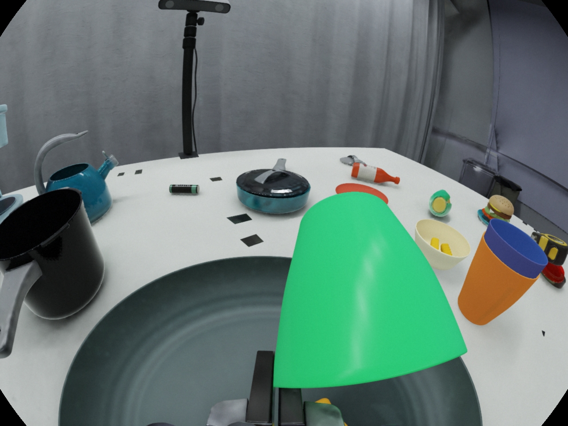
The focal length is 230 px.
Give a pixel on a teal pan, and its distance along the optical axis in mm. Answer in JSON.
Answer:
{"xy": [272, 203], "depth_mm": 304}

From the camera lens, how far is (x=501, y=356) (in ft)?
0.394

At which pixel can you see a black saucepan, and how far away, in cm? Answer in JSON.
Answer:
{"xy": [51, 242], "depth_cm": 10.5}

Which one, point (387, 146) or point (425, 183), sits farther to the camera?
point (387, 146)

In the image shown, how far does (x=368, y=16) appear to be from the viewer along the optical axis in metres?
0.961

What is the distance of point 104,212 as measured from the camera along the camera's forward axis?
0.269 m

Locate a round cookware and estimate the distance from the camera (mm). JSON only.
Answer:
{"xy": [251, 180], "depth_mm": 329}

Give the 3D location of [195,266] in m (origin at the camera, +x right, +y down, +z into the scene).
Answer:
(-0.069, 0.042, 0.167)

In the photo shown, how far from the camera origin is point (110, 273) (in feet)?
0.609

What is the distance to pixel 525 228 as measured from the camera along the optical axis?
368 millimetres

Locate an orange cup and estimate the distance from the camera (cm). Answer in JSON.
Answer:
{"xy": [482, 280], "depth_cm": 14.9}

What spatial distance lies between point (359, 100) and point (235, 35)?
833 millimetres

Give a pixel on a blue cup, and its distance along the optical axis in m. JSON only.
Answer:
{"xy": [516, 240], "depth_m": 0.156}

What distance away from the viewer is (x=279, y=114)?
1.062 m

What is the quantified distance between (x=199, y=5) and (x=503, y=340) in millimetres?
771

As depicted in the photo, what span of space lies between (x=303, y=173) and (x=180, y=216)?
27.2 centimetres

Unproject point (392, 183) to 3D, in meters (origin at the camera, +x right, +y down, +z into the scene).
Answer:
(0.252, -0.068, 0.490)

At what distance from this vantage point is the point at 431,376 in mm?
110

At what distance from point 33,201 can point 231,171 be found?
1.187ft

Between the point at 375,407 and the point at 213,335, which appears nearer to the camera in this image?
the point at 375,407

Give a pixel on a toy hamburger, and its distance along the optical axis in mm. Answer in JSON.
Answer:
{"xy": [500, 201], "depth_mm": 332}

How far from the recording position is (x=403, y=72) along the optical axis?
4.187 ft

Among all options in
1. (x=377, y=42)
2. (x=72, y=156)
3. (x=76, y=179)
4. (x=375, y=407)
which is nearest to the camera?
(x=375, y=407)
